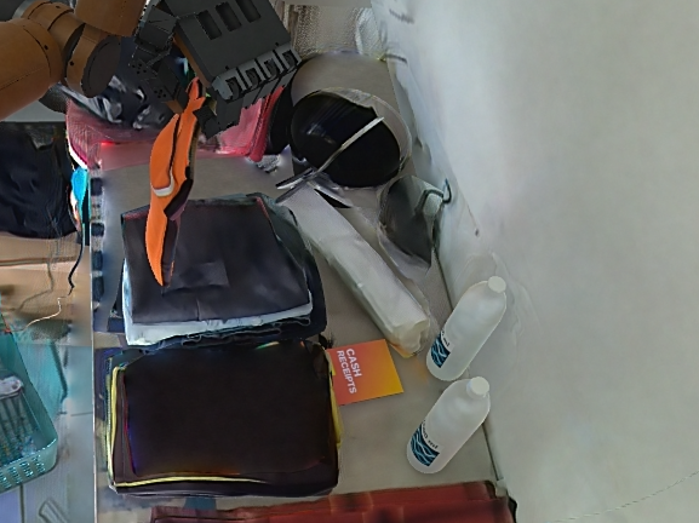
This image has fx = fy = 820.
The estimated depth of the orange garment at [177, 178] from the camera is 1.06 meters.
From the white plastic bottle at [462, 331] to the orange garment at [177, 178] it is 0.56 meters.
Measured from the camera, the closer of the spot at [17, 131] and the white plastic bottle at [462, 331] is the white plastic bottle at [462, 331].
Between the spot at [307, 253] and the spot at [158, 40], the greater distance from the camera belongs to the spot at [307, 253].
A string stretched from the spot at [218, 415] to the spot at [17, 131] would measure 1.12 meters.
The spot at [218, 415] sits 1.30 meters from the camera.
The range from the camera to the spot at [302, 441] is 1.29 meters.
